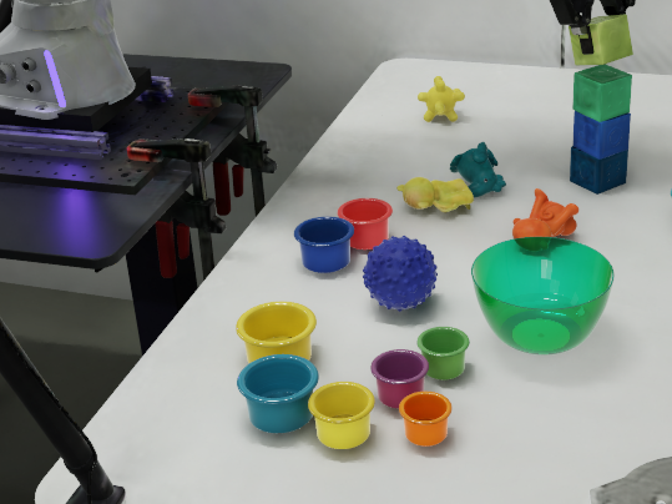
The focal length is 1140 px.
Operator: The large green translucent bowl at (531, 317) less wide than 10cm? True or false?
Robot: false
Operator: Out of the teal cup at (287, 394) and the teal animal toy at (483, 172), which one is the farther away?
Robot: the teal animal toy
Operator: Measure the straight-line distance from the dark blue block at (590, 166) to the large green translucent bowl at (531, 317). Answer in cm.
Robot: approx. 44cm
